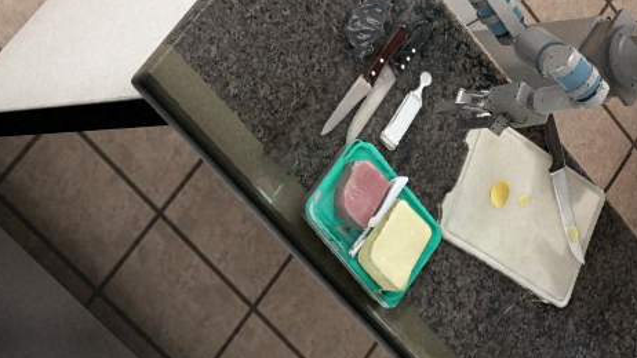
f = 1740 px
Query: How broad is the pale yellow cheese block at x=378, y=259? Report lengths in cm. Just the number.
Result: 15
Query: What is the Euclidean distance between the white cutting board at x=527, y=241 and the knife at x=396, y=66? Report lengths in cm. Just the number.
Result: 47
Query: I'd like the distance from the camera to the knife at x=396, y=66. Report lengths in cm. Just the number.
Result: 324
